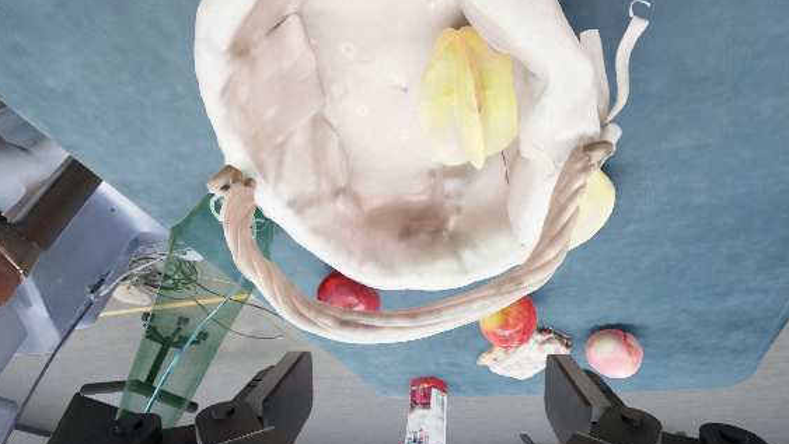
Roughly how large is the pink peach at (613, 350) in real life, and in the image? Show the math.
Real size ≈ 6.7 cm
Opposite edges: (613, 329), (613, 378)
Size in pixels = 378 − 329 = 49 px
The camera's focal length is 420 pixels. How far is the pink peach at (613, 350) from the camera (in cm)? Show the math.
Distance from the camera = focal length × real size ÷ size in pixels = 420 × 6.7 ÷ 49 = 57.4 cm
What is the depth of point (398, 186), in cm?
34.9
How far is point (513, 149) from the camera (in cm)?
29.6
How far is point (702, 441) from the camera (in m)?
0.090
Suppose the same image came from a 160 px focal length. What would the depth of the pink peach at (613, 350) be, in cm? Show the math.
Distance from the camera = focal length × real size ÷ size in pixels = 160 × 6.7 ÷ 49 = 21.9 cm
